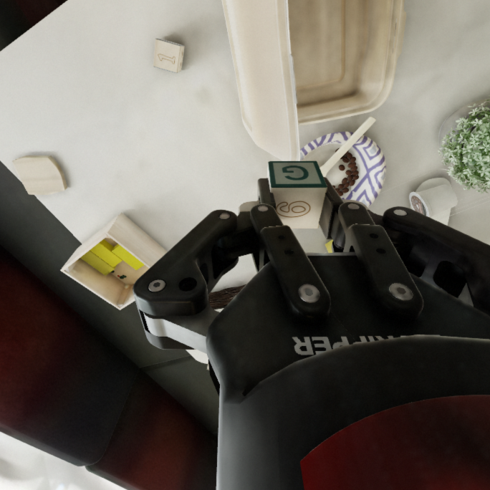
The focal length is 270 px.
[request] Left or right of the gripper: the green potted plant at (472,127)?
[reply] right
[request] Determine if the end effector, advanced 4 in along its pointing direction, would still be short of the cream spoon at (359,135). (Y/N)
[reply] Y
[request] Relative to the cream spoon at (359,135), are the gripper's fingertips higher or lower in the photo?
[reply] lower
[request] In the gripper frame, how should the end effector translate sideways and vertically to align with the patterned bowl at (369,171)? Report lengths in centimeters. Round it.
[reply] right: 17 cm; down: 8 cm
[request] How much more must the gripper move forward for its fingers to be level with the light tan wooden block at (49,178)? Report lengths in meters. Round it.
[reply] 0.24 m
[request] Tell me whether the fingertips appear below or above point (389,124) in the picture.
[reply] below
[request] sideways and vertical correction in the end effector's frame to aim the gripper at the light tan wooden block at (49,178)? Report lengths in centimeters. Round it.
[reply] left: 33 cm; down: 9 cm
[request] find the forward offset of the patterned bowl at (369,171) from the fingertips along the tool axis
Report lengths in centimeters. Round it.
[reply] 23 cm
